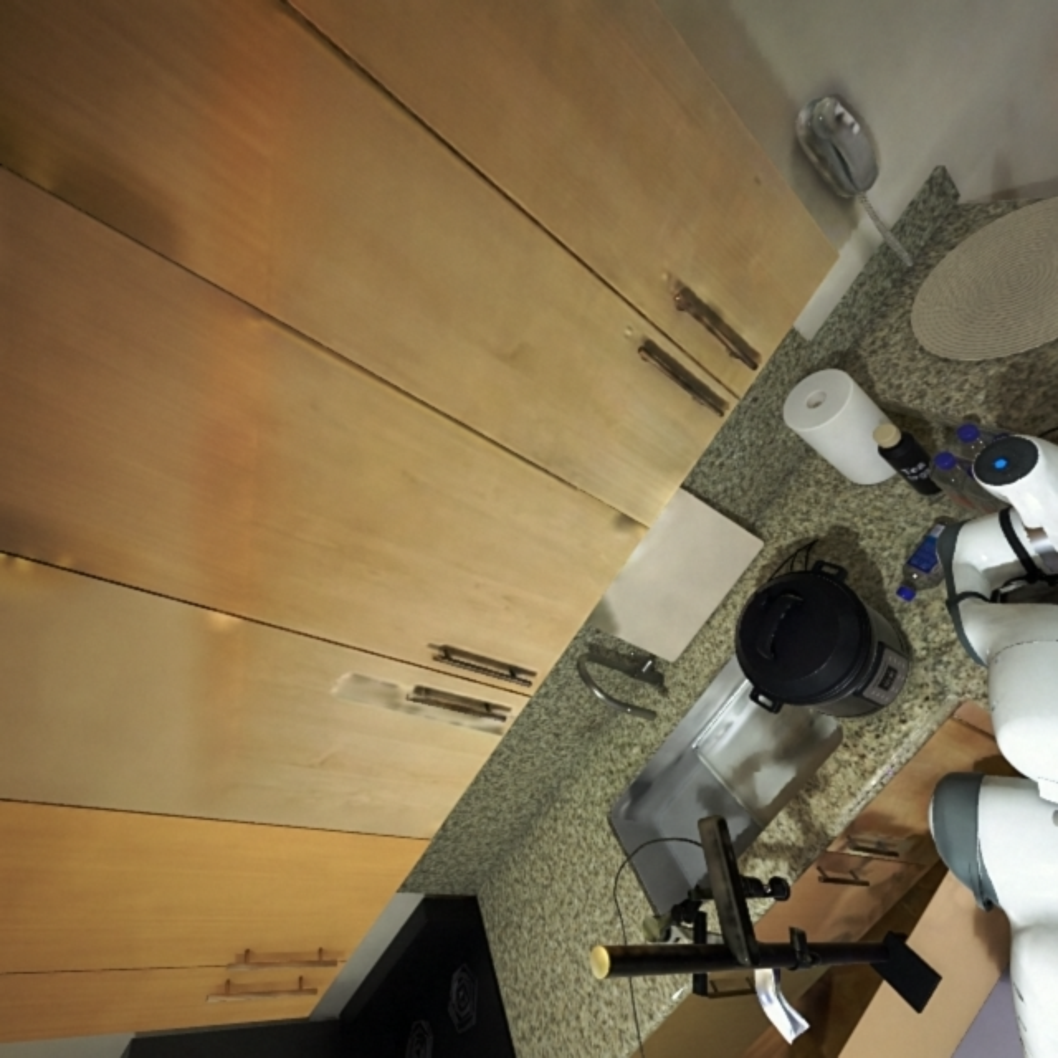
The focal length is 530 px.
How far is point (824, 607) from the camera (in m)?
1.014
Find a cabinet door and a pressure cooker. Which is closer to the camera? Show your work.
Cabinet door: pixel (298, 915), depth ≈ 111.9 cm
Pressure cooker: pixel (852, 660), depth ≈ 96.4 cm
Compare the depths: 96.4 < 111.9
Closer: pressure cooker
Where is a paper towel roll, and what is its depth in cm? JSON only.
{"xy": [835, 428], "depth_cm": 113.1}
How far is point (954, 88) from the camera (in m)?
1.159
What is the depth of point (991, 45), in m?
1.144
